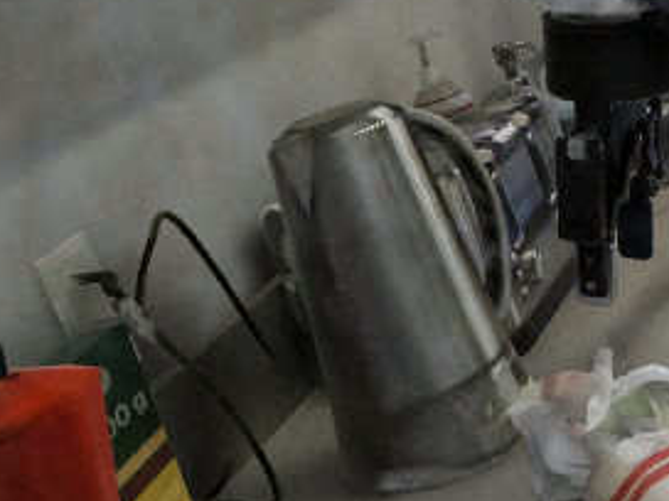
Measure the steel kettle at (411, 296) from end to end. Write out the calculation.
Physical size ≈ 28.3 cm
Edges: (365, 98), (454, 478)
Size in pixels = √((454 − 365)² + (478 − 98)²) = 390 px
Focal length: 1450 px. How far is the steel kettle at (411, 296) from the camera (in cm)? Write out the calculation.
Distance = focal length × physical size / size in pixels = 1450 × 28.3 / 390 = 105.2 cm
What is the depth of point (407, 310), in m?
1.054
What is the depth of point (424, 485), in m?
1.055
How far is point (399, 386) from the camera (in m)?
1.056
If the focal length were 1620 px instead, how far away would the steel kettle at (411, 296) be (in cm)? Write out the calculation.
Distance = focal length × physical size / size in pixels = 1620 × 28.3 / 390 = 117.6 cm
